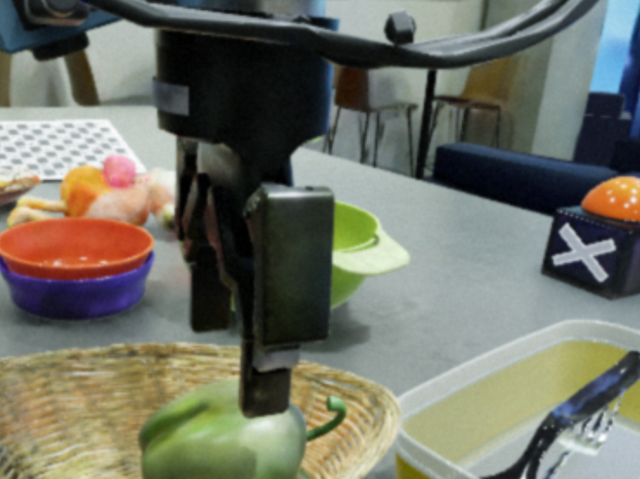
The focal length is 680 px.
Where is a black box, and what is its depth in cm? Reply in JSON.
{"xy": [583, 241], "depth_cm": 74.3}
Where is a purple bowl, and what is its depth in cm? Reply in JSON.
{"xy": [52, 305], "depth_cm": 57.7}
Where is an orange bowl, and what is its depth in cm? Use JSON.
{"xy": [115, 244], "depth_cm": 67.7}
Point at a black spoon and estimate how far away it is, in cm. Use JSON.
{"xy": [609, 389], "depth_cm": 43.8}
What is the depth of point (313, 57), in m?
0.259
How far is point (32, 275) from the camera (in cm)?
56.9
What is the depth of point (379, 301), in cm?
68.6
